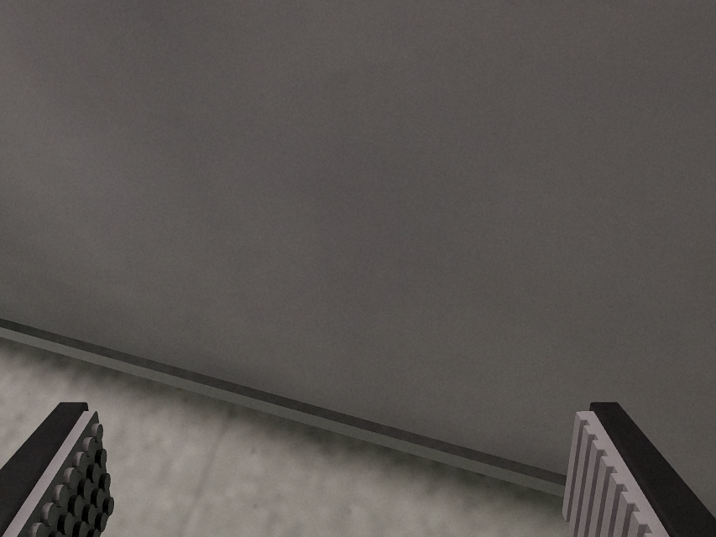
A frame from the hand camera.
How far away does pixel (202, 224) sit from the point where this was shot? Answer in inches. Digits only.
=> 20.9
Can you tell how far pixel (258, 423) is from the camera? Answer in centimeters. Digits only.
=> 90.7
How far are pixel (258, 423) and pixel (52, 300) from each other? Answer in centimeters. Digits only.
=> 30.3
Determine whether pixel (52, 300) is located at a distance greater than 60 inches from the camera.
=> No
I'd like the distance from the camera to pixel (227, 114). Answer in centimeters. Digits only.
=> 40.2
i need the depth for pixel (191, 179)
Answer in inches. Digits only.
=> 18.8
